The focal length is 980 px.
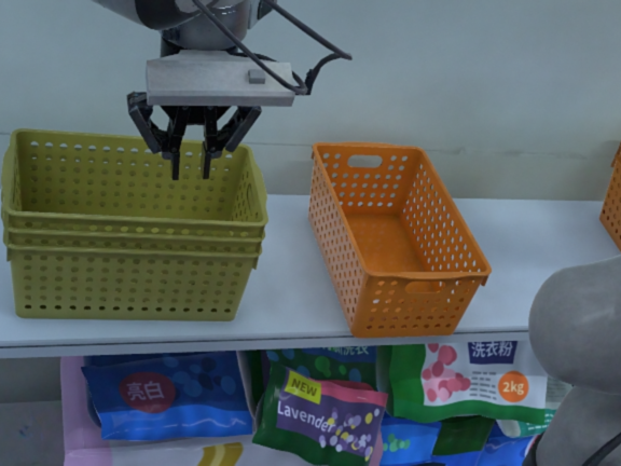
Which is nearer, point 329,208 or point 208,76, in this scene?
point 208,76

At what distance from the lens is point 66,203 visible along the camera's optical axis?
1204 mm

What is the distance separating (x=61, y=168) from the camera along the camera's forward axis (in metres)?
1.179

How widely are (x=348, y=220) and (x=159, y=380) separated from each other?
34.2 cm

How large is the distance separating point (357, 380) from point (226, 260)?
38.6 cm

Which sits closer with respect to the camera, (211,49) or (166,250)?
(211,49)

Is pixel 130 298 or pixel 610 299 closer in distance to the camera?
pixel 610 299

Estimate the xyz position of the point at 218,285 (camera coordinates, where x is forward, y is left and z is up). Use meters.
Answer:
(1.137, 0.106, -0.060)

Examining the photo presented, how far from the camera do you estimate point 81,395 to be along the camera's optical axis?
1379 millimetres

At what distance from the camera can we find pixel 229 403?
133.0 centimetres

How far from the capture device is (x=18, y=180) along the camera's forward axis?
3.802 feet

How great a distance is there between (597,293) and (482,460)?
0.809 meters

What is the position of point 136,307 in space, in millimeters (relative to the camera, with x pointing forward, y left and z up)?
(1140, 200, -86)

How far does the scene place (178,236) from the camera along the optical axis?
107.5cm

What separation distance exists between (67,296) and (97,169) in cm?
16.6

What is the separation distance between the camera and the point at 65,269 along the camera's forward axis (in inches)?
42.57

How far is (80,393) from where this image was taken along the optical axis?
138.2 centimetres

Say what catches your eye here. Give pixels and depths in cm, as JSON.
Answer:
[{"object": "green basket", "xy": [38, 234], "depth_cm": 104.5}]
